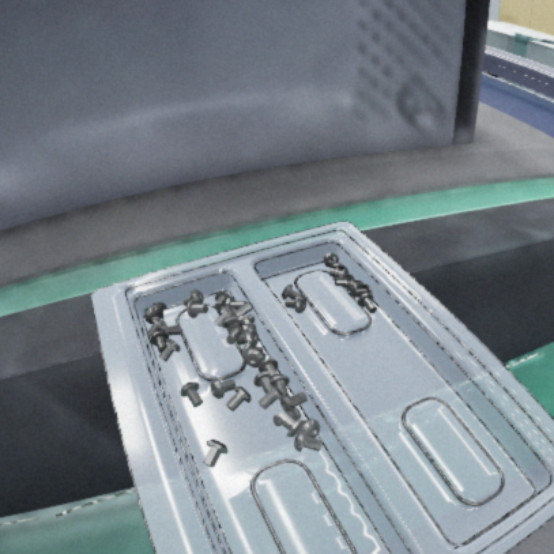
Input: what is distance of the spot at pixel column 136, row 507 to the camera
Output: Roughly 0.209 meters from the viewpoint.
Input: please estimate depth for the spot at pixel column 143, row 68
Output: 0.208 meters.
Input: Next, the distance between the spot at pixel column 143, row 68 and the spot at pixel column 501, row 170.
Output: It comes to 0.230 meters.
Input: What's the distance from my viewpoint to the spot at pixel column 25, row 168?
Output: It's 0.212 meters away.
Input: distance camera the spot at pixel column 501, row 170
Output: Looks like 0.281 meters.
